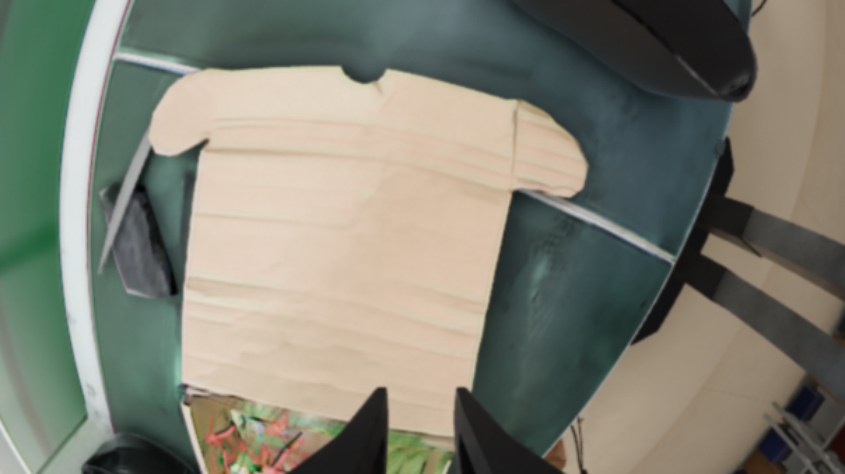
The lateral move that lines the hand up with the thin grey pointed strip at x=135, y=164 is 172 mm left.
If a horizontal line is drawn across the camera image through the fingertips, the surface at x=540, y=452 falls below it.
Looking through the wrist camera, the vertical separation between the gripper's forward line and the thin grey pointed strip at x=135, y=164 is 71 mm up.
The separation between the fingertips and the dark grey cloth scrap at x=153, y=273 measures 194 mm.
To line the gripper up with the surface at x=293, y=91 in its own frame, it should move 62 mm left and 100 mm up.
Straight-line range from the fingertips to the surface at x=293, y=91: 148 mm.
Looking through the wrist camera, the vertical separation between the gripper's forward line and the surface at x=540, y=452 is 162 mm down.
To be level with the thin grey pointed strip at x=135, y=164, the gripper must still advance 90 mm.
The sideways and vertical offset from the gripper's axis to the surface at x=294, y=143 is 60 mm left and 74 mm up.
